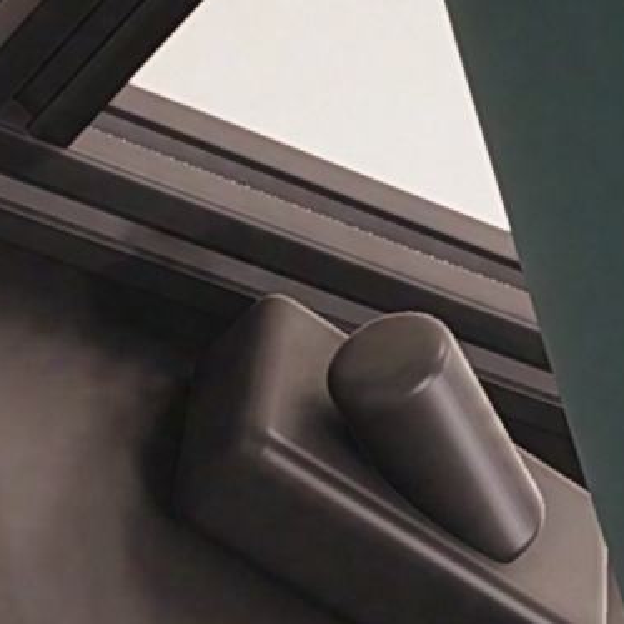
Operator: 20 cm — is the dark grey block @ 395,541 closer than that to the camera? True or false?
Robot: False
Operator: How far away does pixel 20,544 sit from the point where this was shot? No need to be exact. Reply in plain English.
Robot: Somewhere near 45 cm.
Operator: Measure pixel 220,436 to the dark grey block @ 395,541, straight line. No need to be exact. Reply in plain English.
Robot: That's roughly 3 cm.
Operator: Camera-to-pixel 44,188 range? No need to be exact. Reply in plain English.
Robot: Close to 49 cm.
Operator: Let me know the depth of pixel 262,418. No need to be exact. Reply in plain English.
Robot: Maybe 46 cm.
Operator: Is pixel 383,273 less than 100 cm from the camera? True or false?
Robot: True
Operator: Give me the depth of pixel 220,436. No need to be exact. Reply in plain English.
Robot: 47 cm from the camera.
